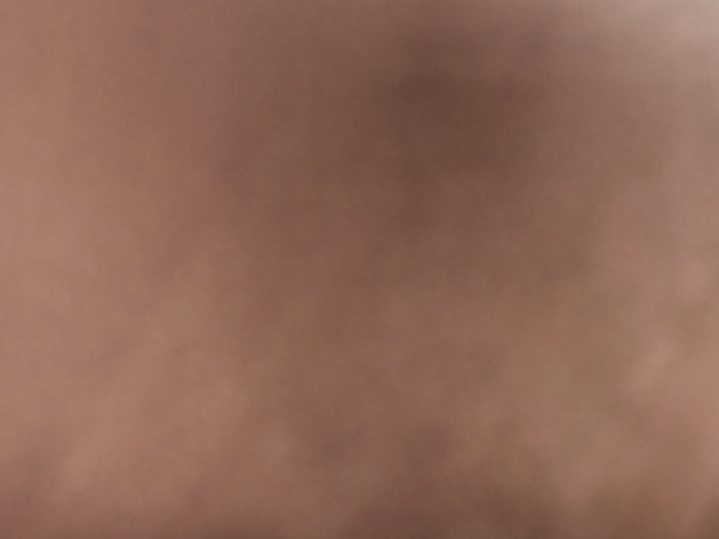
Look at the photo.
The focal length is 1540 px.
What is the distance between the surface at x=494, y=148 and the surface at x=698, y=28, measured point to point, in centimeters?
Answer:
about 2.3 cm
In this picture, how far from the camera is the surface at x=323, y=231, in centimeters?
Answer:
about 15.2 cm
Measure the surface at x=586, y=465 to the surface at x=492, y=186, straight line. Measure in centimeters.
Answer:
about 3.0 cm
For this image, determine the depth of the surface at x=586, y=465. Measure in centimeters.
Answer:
about 15.5 cm
